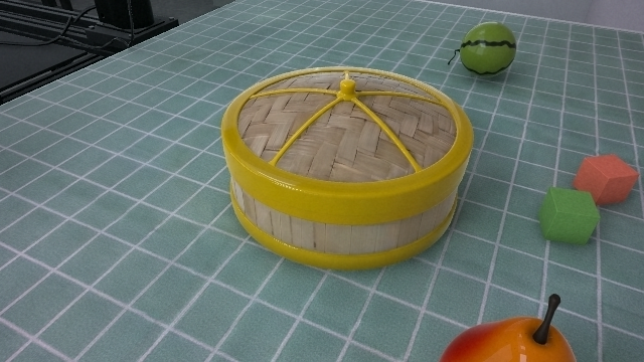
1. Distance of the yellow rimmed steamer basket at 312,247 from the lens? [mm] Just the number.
343
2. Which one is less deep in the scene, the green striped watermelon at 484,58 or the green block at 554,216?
green block
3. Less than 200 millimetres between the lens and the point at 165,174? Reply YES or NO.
NO.
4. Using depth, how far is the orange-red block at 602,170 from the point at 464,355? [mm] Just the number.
275
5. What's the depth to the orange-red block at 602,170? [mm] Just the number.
405
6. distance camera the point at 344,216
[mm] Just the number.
314
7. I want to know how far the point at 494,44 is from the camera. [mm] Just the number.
585
